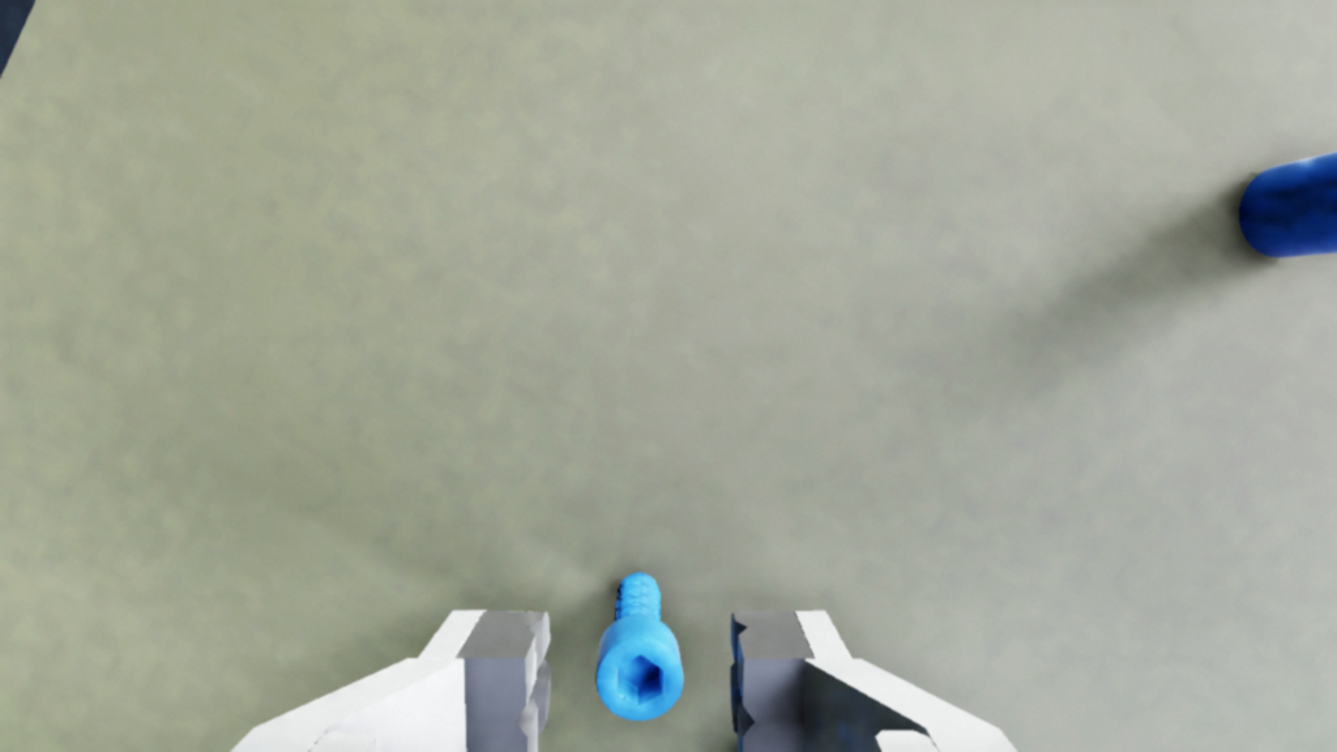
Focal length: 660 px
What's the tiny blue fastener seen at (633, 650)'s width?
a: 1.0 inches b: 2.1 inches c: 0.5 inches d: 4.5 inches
c: 0.5 inches
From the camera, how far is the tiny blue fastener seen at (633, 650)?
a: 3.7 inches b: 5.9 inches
a: 3.7 inches
